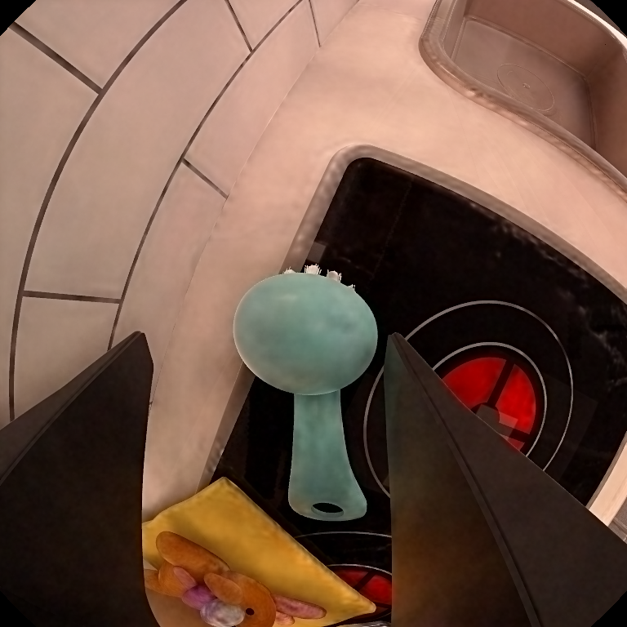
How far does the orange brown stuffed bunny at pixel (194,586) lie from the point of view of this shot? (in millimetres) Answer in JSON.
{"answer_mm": 78}

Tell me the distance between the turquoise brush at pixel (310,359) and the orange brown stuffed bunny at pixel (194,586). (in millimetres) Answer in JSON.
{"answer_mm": 122}

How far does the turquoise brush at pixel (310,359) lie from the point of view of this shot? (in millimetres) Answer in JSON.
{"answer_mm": 68}

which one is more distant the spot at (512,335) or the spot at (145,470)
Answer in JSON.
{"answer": "spot at (145,470)"}

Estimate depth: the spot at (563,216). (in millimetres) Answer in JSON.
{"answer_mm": 88}

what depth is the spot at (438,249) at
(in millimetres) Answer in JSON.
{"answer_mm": 94}

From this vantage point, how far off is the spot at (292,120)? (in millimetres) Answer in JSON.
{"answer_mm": 108}

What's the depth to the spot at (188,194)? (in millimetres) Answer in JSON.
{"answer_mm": 89}

